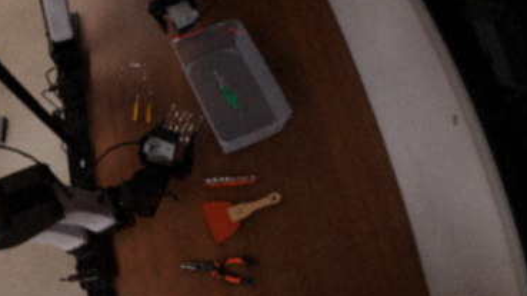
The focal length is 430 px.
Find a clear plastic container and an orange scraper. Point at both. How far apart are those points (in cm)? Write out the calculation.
Clear plastic container: pixel (234, 47), depth ≈ 111.0 cm
Orange scraper: pixel (227, 213), depth ≈ 98.7 cm
Offset across the image ≈ 44.5 cm
Depth offset = 111.0 - 98.7 = 12.3 cm
Straight-line distance = √(offset across the image² + depth offset²) = √(44.5² + 12.3²) = 46.2 cm
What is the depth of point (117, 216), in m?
0.765
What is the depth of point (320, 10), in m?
1.153
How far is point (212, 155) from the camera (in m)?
1.036
